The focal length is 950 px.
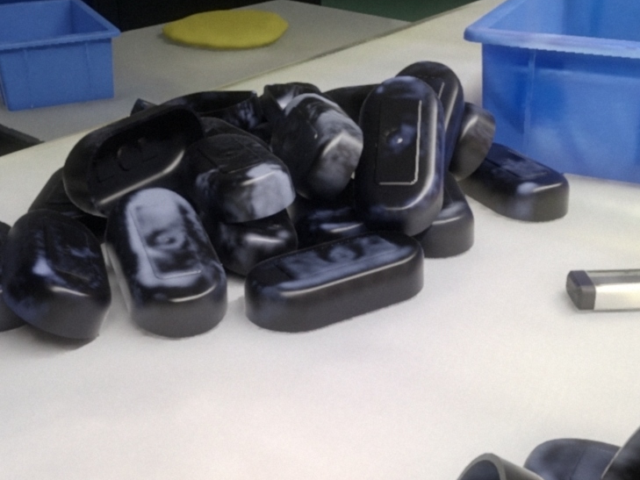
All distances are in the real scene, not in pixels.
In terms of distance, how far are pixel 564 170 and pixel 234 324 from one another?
163 mm

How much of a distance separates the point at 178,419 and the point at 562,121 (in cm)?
20.2

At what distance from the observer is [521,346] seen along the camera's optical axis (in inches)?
9.99

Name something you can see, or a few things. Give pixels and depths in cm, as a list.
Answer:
- yellow cloth (257,29): 90.9 cm
- blue plastic bin (602,62): 34.3 cm
- black shell (297,138): 31.5 cm

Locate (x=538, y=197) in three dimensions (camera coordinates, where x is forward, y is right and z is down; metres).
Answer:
(0.323, 0.074, -0.014)

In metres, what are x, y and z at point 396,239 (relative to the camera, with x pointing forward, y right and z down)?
(0.285, 0.023, 0.000)

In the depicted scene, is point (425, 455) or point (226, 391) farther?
point (226, 391)

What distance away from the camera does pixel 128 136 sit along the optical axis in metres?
0.315

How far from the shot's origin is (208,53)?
2.903 feet

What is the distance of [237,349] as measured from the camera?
0.835 ft

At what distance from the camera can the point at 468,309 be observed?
273mm

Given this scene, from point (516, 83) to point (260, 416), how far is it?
19.0cm

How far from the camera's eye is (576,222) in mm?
327

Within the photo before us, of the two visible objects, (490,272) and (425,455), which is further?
(490,272)

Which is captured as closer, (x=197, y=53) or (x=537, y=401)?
(x=537, y=401)

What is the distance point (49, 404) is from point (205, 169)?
0.093 metres

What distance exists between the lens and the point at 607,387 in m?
0.235

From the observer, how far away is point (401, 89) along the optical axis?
1.021ft
